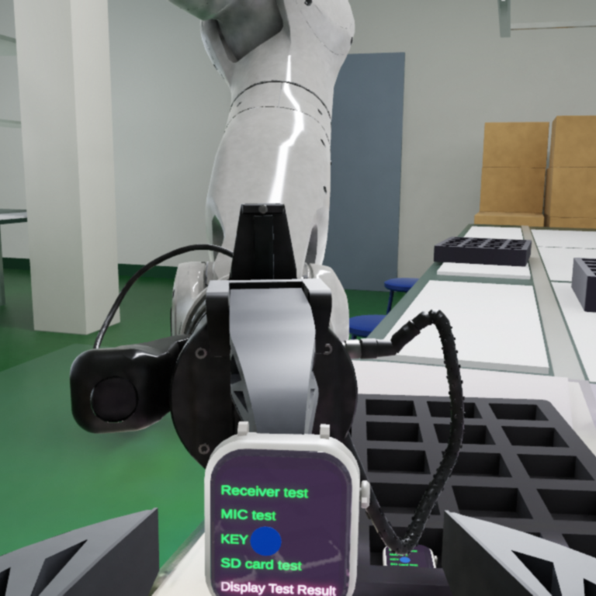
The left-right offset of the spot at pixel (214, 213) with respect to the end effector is 5.2cm left.
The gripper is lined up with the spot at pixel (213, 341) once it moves 2.8cm left and 1.3cm up.
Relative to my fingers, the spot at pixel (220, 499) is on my left.
